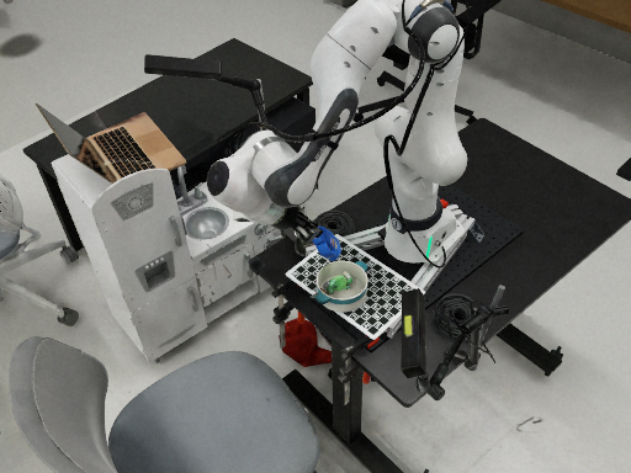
Which of these is closer to the viewer: the office chair at (8, 197) or the point at (364, 301)?
Answer: point at (364, 301)
So how far is the office chair at (8, 197) from the point at (417, 54)? Answer in feet.
Answer: 5.8
Find the distance between the laptop at (152, 145) and the camera. Answer in feet.
Answer: 7.0
